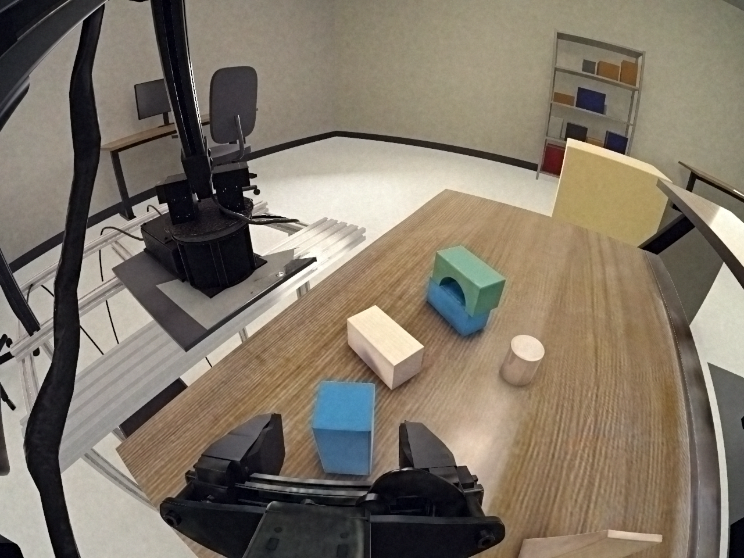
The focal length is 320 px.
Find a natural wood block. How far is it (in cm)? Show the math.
Position in the image: (377, 340)
Edge pixels: (356, 314), (414, 375)
Span in the image = √((414 − 356)² + (375 − 314)²) = 84 px
Real span ≈ 6.6 cm
Depth = focal length × real span ÷ span in the image = 320 × 6.6 ÷ 84 = 25.1 cm
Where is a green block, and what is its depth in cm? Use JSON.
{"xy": [482, 291], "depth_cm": 24.1}
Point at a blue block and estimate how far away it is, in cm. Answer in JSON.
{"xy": [333, 432], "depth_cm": 14.3}
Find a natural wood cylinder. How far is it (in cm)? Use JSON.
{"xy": [517, 358], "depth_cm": 22.0}
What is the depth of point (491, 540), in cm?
6.4
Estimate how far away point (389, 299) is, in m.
0.324
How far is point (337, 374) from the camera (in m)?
0.245
